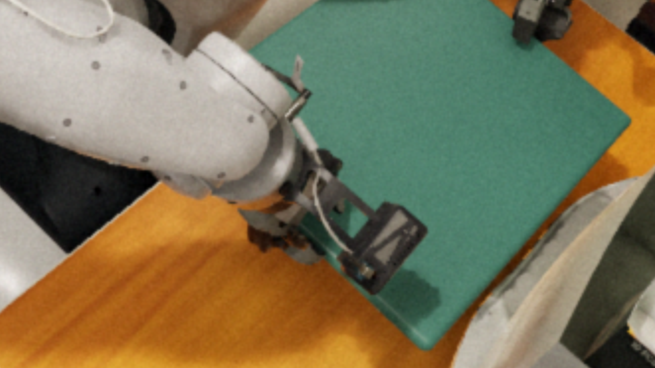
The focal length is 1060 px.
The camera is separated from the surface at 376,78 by 42.3 in.
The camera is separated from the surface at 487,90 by 43.8 in.
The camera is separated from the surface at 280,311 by 42.1 in.
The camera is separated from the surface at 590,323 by 46.2 in.
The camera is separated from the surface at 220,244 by 42.9 in.
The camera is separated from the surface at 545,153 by 43.0 in.
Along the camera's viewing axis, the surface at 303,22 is 42.7 in out.
